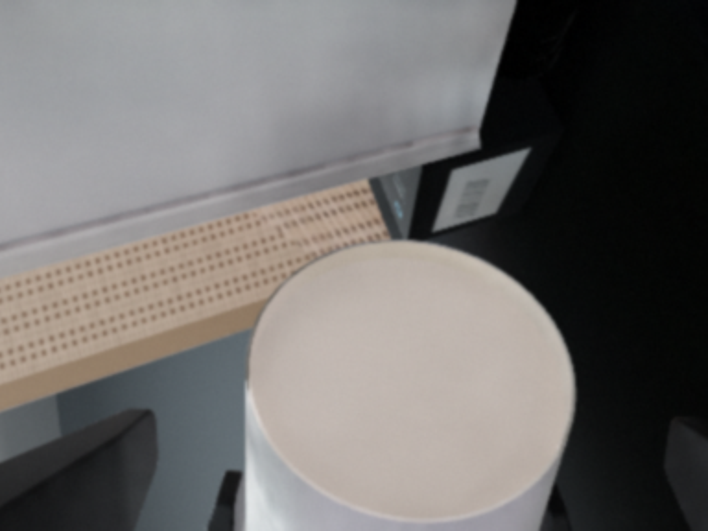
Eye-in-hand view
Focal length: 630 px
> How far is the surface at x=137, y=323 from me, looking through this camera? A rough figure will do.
roughly 95 centimetres
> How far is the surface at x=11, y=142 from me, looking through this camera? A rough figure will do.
roughly 23 centimetres
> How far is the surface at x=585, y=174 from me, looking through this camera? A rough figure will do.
roughly 34 centimetres
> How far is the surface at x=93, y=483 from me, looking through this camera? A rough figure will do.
roughly 9 centimetres
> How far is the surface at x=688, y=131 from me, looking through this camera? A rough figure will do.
roughly 26 centimetres
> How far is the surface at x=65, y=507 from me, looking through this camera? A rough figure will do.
roughly 8 centimetres
